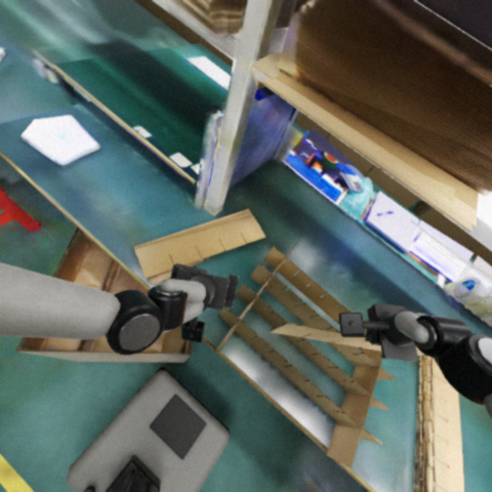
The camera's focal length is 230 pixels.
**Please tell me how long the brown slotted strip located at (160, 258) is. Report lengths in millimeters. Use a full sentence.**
At its longest, the brown slotted strip located at (160, 258) measures roughly 422 mm.

